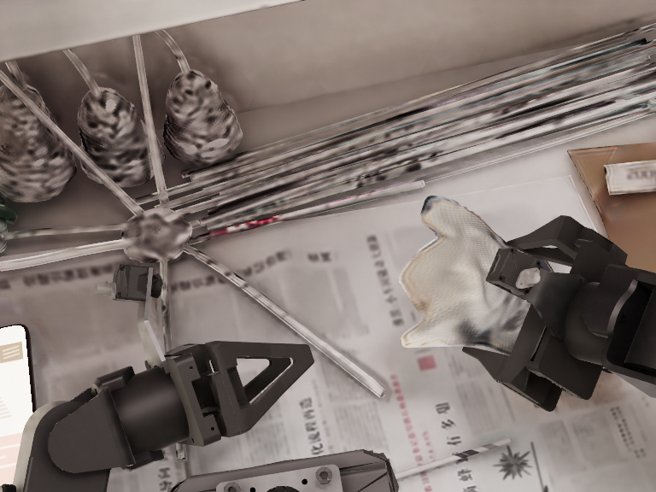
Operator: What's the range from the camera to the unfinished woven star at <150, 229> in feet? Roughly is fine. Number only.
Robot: 5
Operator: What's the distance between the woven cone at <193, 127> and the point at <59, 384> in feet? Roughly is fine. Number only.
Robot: 1
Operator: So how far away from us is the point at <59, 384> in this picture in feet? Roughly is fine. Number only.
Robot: 4
